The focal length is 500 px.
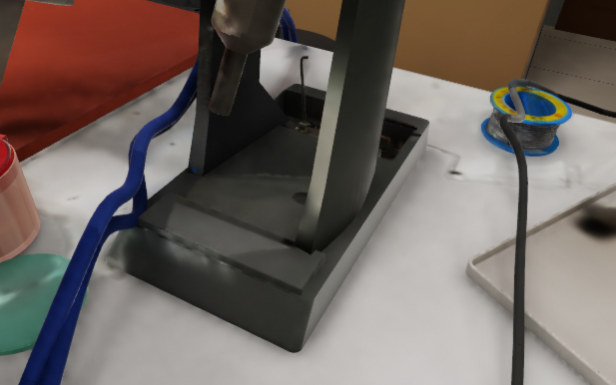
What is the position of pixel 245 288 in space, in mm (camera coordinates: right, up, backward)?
(-20, -31, -161)

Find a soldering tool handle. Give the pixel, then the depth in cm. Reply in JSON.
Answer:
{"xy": [241, 38], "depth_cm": 15.6}

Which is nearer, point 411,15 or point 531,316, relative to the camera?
point 531,316

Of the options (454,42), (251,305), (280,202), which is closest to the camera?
(251,305)

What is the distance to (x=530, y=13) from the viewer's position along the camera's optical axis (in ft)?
5.747

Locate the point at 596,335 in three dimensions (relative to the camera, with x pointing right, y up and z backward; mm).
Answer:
(97, -48, -169)

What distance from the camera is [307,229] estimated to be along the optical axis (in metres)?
0.164

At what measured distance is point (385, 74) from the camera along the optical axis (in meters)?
0.165

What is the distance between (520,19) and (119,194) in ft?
6.253

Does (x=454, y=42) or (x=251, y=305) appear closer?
(x=251, y=305)

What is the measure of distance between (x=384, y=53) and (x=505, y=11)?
1858 mm

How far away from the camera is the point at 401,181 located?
0.741 feet

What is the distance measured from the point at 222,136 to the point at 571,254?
0.481 feet

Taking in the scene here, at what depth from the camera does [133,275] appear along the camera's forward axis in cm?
18.1

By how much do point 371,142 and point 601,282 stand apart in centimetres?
10.2

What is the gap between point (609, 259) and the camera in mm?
198

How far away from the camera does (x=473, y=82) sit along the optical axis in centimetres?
197.3

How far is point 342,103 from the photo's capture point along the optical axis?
0.489ft

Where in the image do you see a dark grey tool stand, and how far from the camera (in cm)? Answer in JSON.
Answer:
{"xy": [225, 214], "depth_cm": 17.8}
